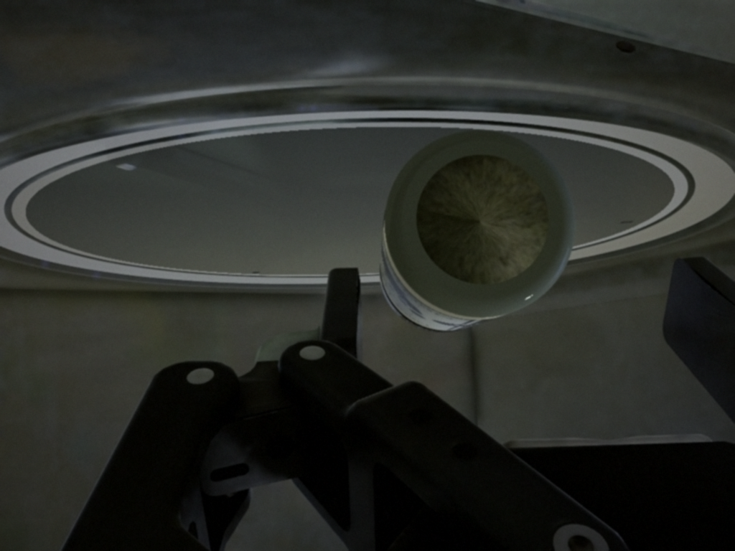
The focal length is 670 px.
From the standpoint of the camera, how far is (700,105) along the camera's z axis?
0.151m

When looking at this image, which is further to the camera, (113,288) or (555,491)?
(113,288)

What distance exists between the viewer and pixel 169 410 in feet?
0.331

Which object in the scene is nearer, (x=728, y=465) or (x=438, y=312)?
(x=728, y=465)

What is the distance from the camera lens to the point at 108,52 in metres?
0.110

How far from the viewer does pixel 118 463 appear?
3.53 inches

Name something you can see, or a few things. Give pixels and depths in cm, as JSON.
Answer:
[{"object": "small jar", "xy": [443, 244], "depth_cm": 15.2}]

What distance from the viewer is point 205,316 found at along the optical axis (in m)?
0.408

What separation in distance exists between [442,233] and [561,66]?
1.79 inches

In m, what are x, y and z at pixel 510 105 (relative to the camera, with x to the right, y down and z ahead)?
(0.029, -0.034, 0.134)

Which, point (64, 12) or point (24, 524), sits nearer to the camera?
point (64, 12)

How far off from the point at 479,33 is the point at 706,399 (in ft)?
0.904

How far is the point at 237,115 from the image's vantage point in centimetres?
13.3

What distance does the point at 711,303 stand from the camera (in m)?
0.139

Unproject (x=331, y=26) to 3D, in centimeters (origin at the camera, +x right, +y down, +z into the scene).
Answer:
(-0.6, -3.9, 10.5)

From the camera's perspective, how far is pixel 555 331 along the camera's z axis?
1.360 feet

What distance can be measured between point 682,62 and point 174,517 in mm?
113

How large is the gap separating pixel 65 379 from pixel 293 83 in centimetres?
28.7
